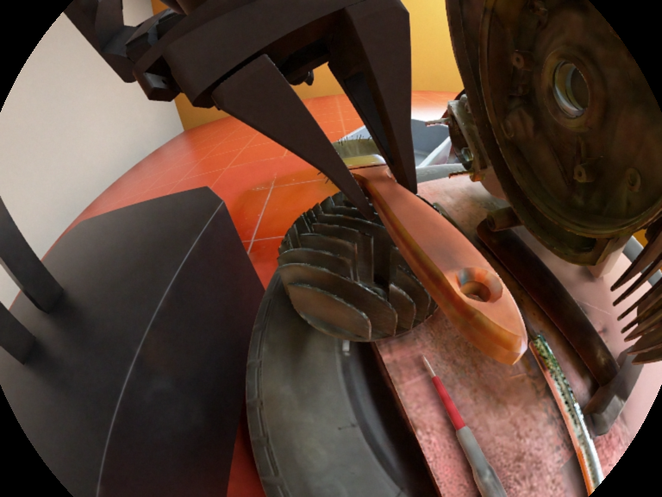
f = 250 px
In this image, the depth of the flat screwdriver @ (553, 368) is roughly 0.101 meters.
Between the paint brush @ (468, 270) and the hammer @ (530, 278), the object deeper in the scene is the hammer.
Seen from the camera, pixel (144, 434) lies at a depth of 0.121 meters.
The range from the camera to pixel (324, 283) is 0.147 meters.
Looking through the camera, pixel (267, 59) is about 0.051 meters away.
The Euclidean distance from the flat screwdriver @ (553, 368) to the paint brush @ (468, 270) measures 0.145 meters.
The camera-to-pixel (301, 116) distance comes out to 0.065 meters.
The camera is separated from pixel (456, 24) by 0.134 meters.
